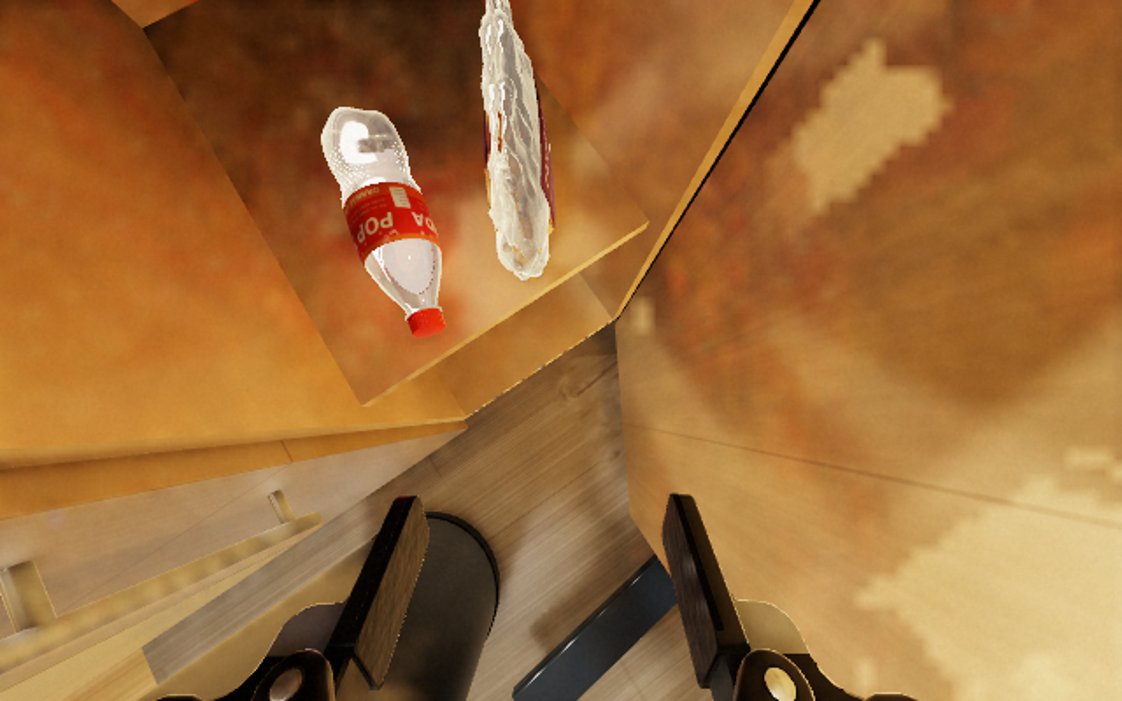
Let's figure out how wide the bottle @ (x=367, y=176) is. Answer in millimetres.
It measures about 72 mm.
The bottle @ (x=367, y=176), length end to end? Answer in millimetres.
About 196 mm.
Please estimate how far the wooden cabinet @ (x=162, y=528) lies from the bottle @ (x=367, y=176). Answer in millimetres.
My estimate is 286 mm.
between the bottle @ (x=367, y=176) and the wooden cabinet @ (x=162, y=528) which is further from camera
the bottle
